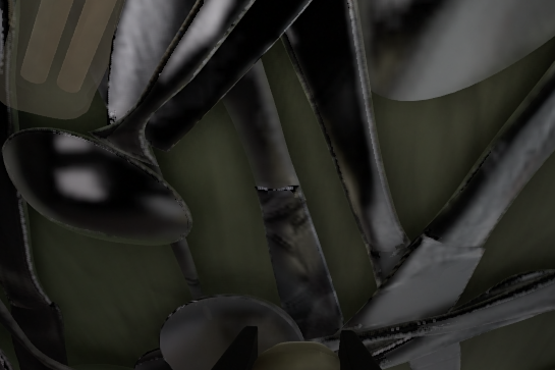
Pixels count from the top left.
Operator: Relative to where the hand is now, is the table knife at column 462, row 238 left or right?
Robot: Looks like right.
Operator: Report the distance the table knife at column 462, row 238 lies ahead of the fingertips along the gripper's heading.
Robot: 1.6 centimeters along the approach axis.
